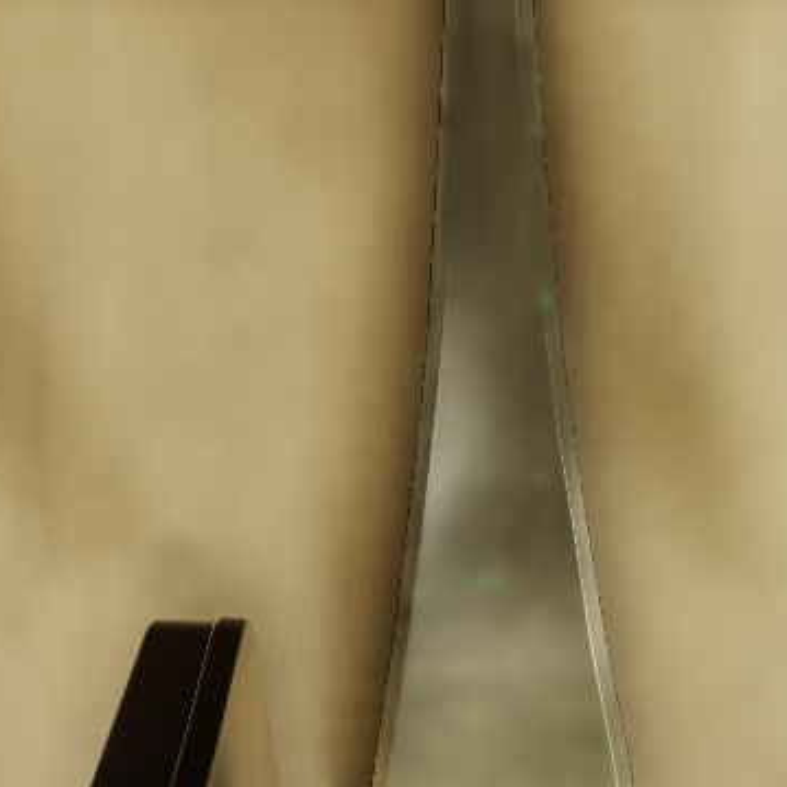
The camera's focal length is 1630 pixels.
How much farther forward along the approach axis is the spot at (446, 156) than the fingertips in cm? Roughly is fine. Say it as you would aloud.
two centimetres
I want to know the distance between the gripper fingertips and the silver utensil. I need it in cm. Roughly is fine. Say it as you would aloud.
one centimetre
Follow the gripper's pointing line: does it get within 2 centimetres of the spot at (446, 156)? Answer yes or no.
no
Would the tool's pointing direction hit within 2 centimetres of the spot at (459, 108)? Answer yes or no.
no
